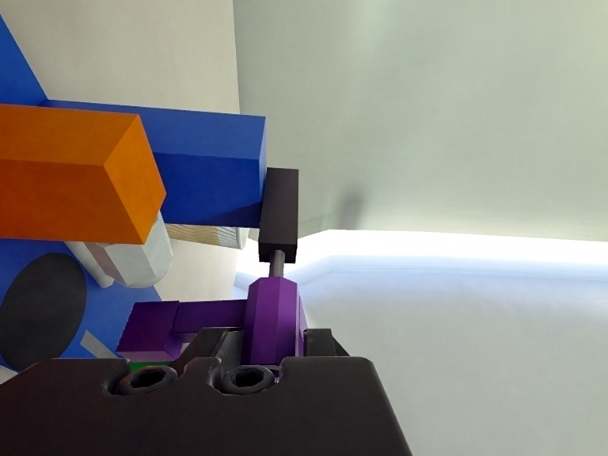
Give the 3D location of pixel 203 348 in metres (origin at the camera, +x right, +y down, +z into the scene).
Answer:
(-0.023, 0.027, 0.069)

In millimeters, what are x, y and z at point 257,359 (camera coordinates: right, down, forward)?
(-14, 39, 90)

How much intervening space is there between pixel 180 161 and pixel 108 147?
4.9 centimetres

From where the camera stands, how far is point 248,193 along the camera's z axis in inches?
5.23

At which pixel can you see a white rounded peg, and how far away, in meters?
(142, 274), 0.103 meters

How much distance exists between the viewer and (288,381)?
28 millimetres

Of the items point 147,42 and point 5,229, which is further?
point 147,42

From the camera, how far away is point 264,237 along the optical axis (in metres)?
0.123

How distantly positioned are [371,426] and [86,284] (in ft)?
0.642

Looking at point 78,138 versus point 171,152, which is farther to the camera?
point 171,152

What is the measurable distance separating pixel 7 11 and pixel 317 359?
0.190 metres

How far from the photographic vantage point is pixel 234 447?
0.020 meters

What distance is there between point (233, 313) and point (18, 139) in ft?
0.267

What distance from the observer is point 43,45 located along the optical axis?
0.147 metres

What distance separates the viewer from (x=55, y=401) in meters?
0.025

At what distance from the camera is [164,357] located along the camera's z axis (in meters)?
0.116

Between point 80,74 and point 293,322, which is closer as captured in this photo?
point 293,322

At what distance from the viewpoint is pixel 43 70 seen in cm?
14.8
